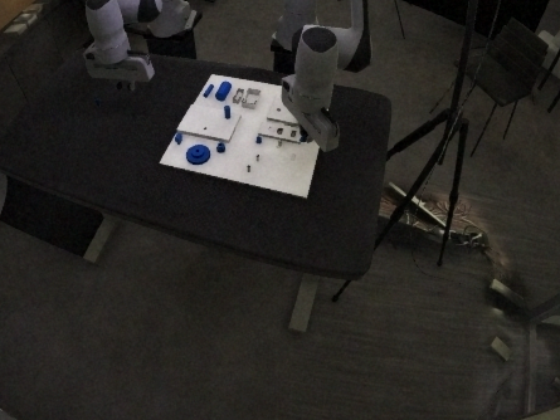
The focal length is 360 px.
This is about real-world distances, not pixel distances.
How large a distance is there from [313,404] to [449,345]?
64.0 centimetres

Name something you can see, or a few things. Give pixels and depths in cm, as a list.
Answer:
- white task board [277, 165]: 90.2 cm

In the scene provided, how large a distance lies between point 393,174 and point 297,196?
1.170 metres

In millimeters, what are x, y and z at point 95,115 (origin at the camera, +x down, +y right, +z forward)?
(-288, -564, 986)

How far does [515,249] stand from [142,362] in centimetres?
187.7

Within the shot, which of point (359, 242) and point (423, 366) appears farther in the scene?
point (423, 366)

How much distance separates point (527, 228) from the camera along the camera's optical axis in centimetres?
173.6

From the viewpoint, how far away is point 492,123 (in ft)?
7.124

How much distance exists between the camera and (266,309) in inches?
57.47

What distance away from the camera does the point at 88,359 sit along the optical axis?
50.33 inches

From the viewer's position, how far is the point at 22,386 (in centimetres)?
116.3

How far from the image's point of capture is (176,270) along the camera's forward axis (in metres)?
1.525

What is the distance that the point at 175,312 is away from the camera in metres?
1.426

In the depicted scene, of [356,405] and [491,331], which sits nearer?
[356,405]

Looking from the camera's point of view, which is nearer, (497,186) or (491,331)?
(491,331)

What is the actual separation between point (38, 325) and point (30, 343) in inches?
3.80

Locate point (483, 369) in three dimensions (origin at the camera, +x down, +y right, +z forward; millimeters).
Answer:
(707, 907, 1336)

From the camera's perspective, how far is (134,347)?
132.9 centimetres
